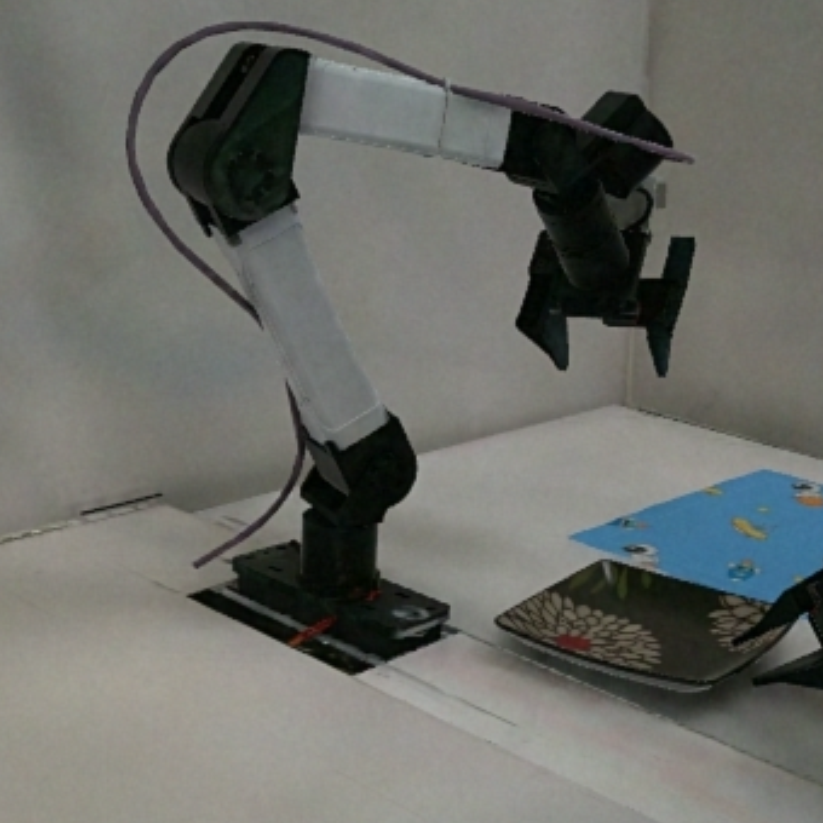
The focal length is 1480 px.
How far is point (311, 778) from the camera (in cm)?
96.8
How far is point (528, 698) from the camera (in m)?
1.103
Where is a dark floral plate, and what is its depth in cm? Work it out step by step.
Pixel: (628, 601)
Edges: (530, 595), (762, 657)
Apparent span = √((762 − 530)² + (657 − 595)²) = 240 px
True span ≈ 19.9 cm
Depth = focal length × true span ÷ apparent span = 1480 × 19.9 ÷ 240 = 122.7 cm
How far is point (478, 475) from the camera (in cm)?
161.5
